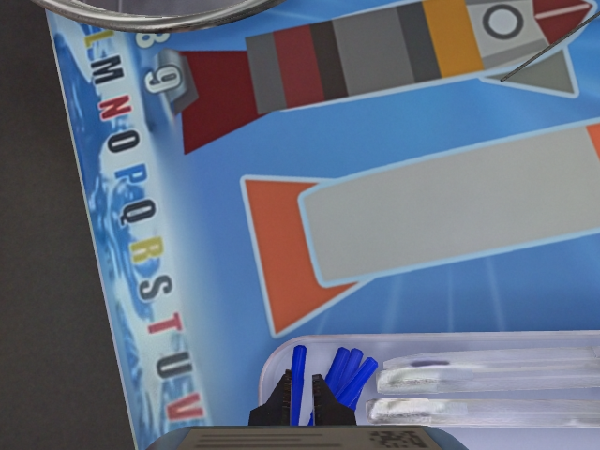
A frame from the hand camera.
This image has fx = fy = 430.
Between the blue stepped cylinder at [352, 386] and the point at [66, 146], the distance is 16.4 inches.
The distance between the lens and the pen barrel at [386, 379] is 7.2 inches.
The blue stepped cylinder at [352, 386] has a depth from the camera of 7.3 inches.
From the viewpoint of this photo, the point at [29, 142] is 17.8 inches away.
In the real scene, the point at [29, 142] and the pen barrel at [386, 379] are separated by 17.6 inches, point to point.
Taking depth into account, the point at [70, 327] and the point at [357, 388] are 13.8 inches apart.
